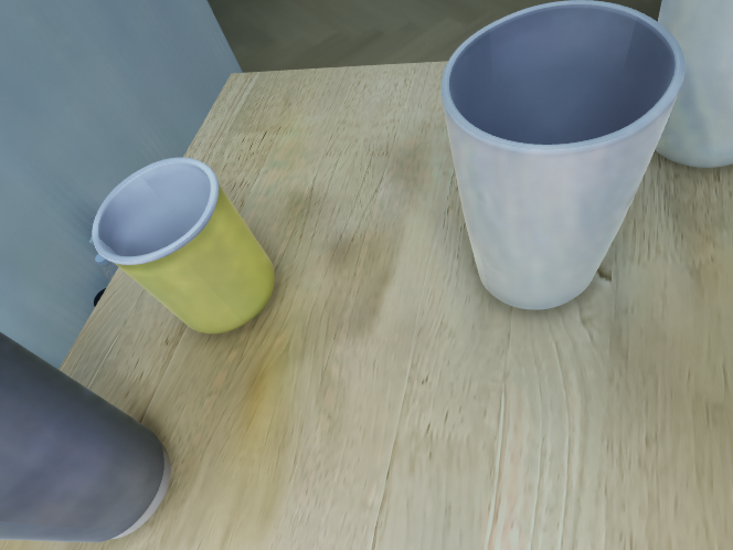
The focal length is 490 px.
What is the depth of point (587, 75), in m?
0.22
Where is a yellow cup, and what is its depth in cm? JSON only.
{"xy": [165, 223], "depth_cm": 31.7}
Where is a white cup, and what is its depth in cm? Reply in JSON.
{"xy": [558, 138], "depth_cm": 25.4}
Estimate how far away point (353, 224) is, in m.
0.34
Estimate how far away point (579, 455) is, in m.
0.24
